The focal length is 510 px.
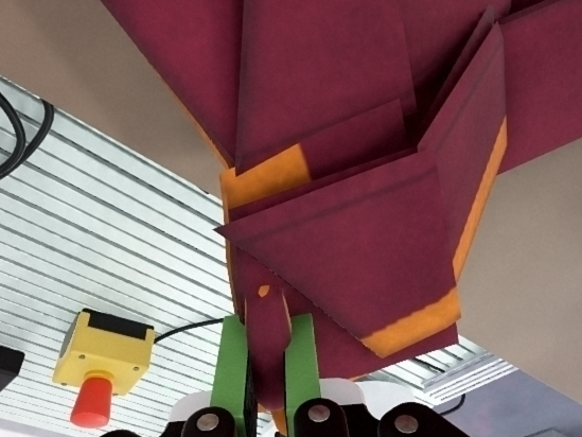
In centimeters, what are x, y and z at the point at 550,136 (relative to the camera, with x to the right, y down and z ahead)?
(11.4, -3.6, 22.0)

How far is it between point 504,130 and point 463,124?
0.054m

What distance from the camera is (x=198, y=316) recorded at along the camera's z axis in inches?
21.77

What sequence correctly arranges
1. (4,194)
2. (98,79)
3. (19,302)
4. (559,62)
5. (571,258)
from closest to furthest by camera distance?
(559,62), (98,79), (571,258), (4,194), (19,302)

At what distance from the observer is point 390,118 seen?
0.141 m

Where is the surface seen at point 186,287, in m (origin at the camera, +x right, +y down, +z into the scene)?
(-0.106, 0.070, 0.517)

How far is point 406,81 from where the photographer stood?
0.142 m

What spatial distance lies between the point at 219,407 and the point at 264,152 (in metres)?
0.064

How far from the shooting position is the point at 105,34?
0.202 meters

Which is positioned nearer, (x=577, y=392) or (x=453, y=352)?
(x=577, y=392)

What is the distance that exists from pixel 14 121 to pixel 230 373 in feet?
0.978

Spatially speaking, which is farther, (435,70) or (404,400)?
(404,400)

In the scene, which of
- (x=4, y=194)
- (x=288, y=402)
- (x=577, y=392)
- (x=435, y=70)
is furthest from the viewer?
(x=577, y=392)

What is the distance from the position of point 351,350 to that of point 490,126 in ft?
0.290

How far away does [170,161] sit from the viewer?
0.250m

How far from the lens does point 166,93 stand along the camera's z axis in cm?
22.3

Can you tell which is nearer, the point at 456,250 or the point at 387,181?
the point at 387,181

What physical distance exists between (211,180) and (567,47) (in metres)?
0.168

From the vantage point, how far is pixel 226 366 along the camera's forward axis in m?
0.135

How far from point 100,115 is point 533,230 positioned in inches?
9.79

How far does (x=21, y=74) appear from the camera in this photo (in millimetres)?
213

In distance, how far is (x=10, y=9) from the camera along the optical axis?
0.193 metres

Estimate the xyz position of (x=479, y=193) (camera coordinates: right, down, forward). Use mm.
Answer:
(65, -9, 175)
